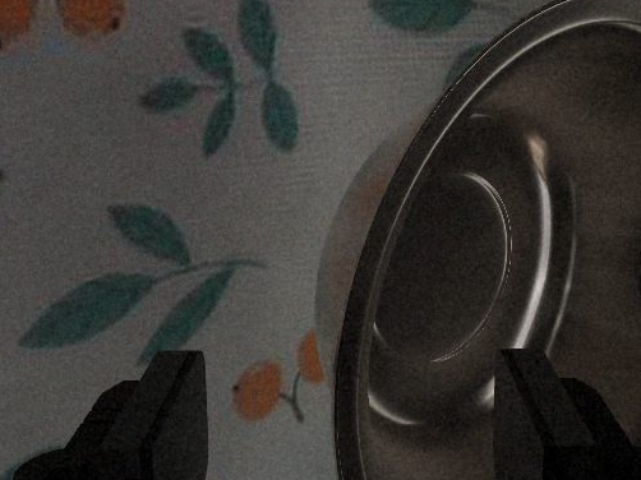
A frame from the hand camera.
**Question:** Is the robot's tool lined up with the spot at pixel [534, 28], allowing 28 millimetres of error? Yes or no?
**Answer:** No

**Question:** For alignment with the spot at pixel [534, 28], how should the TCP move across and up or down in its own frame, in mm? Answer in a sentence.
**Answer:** Move the gripper 31 millimetres right and 60 millimetres up.

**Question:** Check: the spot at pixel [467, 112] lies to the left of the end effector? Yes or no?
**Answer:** No

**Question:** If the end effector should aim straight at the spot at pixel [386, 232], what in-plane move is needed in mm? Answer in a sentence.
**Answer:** Jog 6 millimetres right and 29 millimetres up.

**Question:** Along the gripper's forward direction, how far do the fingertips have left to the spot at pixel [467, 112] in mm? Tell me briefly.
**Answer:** Roughly 17 millimetres.

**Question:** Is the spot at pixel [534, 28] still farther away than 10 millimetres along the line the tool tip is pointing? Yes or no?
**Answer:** Yes

